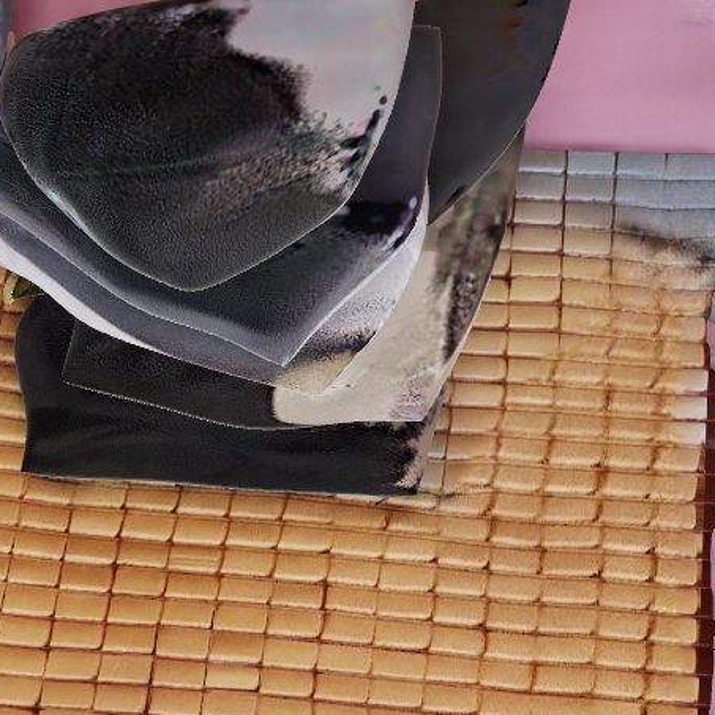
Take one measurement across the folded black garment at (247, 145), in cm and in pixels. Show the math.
Real size ~ 23.6 cm
Opposite edges: (13, 145), (376, 145)
Apparent size = 376 - 13 = 363 px
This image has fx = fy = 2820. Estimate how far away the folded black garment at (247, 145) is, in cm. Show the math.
Depth = focal length * real size / apparent size = 2820 * 23.6 / 363 = 183.3 cm
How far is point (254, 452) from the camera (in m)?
1.923
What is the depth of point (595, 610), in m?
1.904
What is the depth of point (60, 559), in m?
1.945
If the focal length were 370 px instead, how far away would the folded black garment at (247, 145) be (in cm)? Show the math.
Depth = focal length * real size / apparent size = 370 * 23.6 / 363 = 24.1 cm
